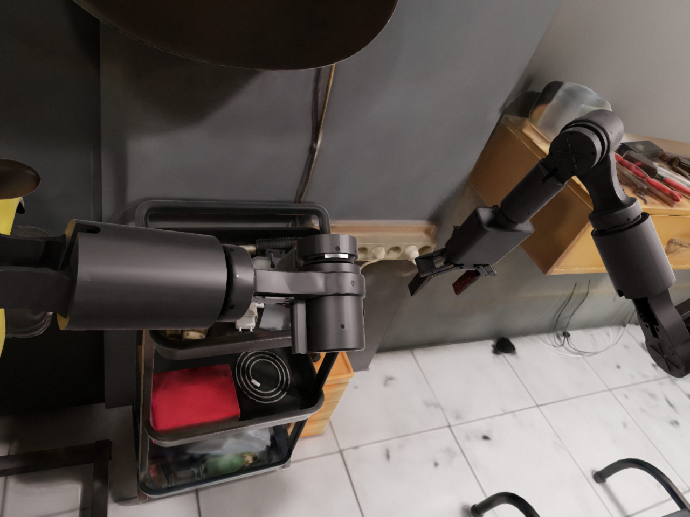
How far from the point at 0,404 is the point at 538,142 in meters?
1.39

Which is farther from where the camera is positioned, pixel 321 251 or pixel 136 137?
pixel 136 137

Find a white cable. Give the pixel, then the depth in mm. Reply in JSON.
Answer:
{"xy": [256, 383], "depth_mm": 1082}

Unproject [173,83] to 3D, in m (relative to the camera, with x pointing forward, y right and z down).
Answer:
(0.739, -0.265, -0.271)

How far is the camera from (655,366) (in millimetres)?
2114

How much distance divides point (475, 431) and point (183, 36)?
4.718 feet

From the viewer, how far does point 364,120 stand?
910 mm

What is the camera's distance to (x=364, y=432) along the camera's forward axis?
1.45m

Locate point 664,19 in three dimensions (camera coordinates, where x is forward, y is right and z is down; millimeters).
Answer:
(1053, 704, -528)

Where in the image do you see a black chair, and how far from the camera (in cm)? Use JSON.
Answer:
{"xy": [641, 465], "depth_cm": 143.2}

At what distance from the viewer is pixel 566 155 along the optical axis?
0.60 m

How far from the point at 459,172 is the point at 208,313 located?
87.6 cm

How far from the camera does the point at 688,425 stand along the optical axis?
1.89 metres

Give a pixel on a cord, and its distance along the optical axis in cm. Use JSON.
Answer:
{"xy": [303, 191], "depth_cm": 96.7}

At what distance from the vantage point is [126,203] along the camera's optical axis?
858 millimetres

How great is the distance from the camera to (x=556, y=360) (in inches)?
76.76

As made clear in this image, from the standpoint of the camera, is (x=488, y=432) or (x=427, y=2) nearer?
(x=427, y=2)

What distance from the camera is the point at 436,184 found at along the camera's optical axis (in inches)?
43.32

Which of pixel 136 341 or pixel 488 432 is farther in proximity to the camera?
pixel 488 432

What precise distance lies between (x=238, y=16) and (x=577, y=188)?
69.0 centimetres
